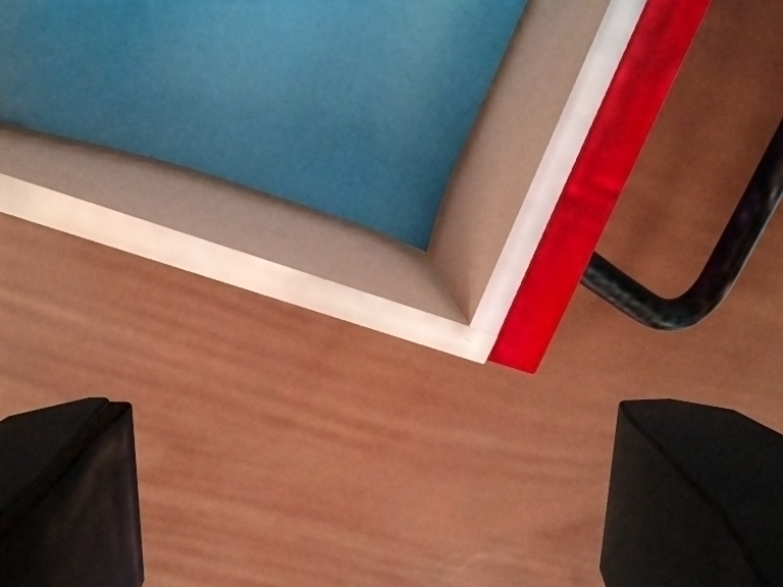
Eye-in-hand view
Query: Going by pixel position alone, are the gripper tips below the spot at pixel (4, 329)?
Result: Yes.
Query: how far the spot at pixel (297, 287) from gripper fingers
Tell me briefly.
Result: About 4.3 centimetres straight-line.
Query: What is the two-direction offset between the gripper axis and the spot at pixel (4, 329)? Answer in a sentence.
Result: Shift 10.1 centimetres left and 2.2 centimetres down.
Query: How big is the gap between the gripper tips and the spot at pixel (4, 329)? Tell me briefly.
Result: Roughly 15.5 centimetres.
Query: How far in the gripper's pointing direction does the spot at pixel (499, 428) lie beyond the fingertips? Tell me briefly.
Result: About 13.4 centimetres.
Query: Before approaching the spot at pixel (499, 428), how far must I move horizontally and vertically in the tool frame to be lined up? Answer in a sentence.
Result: You'd move 3.5 centimetres right and 6.0 centimetres down.
